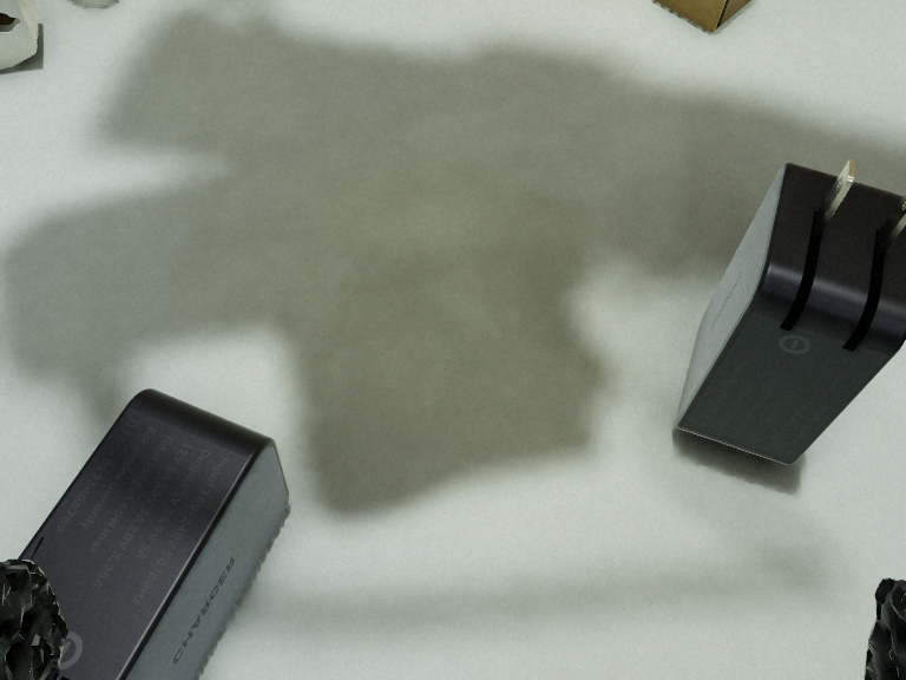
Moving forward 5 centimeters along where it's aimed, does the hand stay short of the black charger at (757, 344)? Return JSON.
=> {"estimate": true}
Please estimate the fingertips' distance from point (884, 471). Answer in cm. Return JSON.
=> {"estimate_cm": 16.5}
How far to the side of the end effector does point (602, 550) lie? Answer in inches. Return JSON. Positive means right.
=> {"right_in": 1.3}
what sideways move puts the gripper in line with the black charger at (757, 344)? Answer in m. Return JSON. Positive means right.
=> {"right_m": 0.061}
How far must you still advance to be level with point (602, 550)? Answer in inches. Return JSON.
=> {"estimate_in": 3.4}
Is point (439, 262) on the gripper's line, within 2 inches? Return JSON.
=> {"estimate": true}
